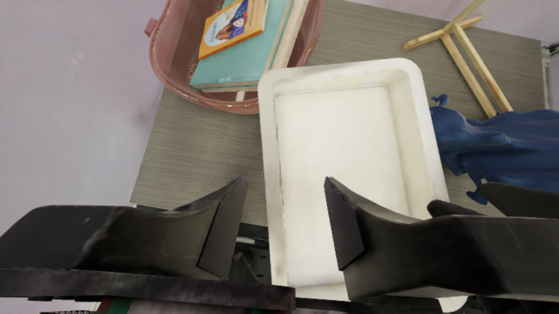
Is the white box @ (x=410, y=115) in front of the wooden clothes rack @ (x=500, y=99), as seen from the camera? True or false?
true
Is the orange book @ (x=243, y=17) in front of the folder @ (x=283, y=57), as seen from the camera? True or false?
false
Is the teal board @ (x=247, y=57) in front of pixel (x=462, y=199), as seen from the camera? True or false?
true
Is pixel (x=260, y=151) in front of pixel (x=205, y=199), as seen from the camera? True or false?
false
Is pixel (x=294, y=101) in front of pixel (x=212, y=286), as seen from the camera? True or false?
false
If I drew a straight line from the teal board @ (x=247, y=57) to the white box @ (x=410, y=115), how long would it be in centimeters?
Around 32.1 cm.
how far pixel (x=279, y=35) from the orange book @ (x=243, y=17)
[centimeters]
About 11.5 cm apart.
